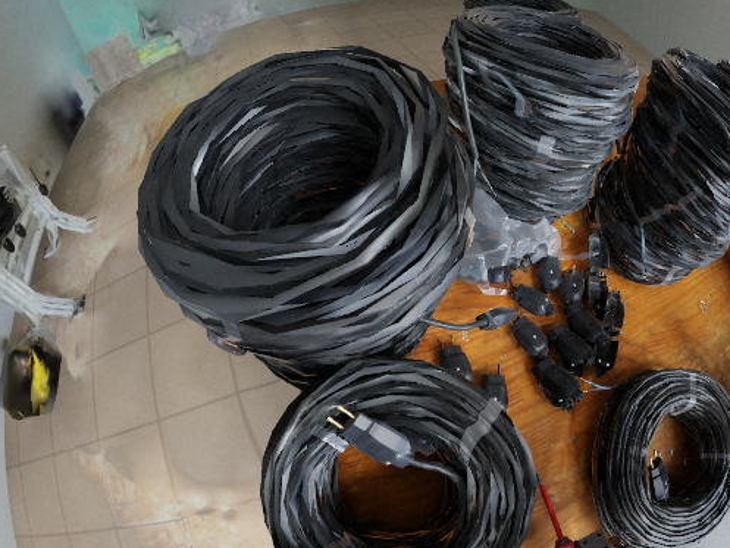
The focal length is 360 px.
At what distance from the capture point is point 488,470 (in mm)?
281

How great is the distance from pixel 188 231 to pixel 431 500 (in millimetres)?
439

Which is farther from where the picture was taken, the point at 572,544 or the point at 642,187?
the point at 642,187

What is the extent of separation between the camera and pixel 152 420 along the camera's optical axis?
127.4 cm

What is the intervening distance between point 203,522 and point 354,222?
1.429 meters

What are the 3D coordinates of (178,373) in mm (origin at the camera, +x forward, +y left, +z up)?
(1372, 826, -419)

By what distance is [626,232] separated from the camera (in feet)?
1.634

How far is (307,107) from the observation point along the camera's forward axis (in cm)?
34.4

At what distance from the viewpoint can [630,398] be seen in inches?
14.97

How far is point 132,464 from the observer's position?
1.177m

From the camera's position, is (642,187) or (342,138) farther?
(642,187)

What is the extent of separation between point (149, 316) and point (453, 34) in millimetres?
1725

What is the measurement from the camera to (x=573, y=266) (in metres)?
0.557

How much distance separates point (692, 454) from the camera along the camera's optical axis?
35.8 centimetres

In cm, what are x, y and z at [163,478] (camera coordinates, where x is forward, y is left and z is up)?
(114.5, 86.2, -81.7)

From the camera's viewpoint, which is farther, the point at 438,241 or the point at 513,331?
the point at 513,331

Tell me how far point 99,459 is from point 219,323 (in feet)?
5.587
